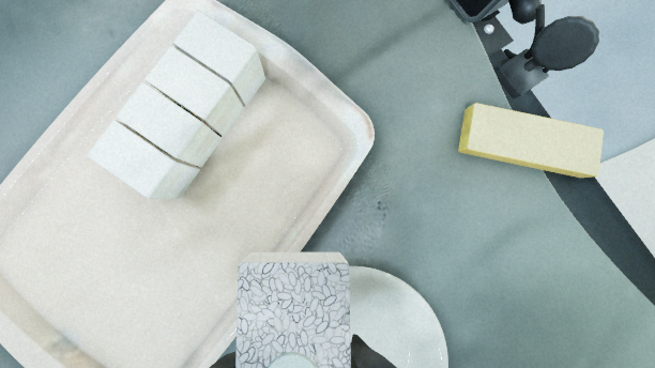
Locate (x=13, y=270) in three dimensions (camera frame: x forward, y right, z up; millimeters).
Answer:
(156, -181, -50)

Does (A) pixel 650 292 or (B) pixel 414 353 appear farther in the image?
(A) pixel 650 292

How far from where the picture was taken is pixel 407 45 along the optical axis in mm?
190

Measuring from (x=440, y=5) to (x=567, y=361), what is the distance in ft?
0.747

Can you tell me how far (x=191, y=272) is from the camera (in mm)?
165

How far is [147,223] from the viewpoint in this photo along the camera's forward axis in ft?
0.540

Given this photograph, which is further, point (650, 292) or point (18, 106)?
point (650, 292)

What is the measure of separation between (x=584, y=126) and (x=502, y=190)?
0.058 metres

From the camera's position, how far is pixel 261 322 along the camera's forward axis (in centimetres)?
9.5

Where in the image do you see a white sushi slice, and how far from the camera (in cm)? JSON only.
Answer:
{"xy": [199, 37], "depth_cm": 13.7}

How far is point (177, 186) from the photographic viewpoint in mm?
152

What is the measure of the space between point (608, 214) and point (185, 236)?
256mm

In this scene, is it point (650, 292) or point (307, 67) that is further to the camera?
point (650, 292)

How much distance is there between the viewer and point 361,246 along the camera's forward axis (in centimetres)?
17.8

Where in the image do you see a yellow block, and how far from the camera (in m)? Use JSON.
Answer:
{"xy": [526, 141], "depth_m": 0.180}

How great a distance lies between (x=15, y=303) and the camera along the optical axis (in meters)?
0.151

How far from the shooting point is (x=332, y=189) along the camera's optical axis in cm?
16.6

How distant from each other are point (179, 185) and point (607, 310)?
0.257 metres

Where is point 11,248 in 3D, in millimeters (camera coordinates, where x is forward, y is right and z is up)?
(156, -184, -38)
